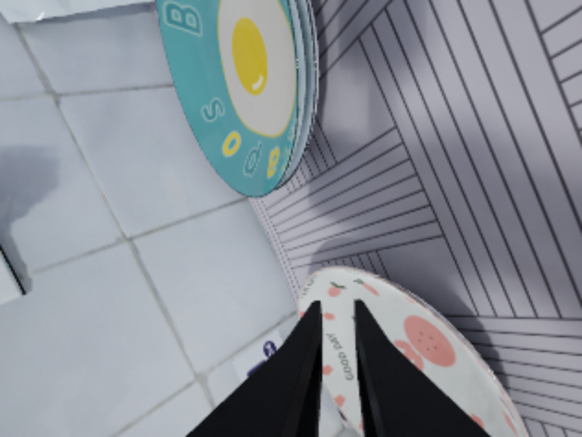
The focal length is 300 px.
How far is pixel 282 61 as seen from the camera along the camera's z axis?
0.654 feet

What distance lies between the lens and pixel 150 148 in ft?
1.126

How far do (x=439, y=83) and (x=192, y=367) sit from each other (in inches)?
12.33

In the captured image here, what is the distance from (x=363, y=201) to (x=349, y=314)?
0.359ft

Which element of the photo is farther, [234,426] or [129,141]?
[129,141]

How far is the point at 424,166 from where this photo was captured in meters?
0.162

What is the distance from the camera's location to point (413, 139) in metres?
0.162

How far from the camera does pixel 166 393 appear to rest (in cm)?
29.2

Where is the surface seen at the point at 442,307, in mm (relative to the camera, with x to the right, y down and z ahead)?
(104, 59, 186)

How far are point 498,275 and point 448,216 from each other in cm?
4.1

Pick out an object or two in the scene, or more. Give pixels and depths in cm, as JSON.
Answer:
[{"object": "teal fried egg plate", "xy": [260, 52], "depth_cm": 21.7}]

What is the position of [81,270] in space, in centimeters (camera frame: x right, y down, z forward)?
(-17.3, 4.5, 29.3)

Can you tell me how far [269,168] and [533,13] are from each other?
17.8cm

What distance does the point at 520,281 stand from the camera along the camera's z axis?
139 millimetres

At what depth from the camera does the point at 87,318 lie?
286 millimetres

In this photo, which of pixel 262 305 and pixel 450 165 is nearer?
pixel 450 165

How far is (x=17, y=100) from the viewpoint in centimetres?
30.8
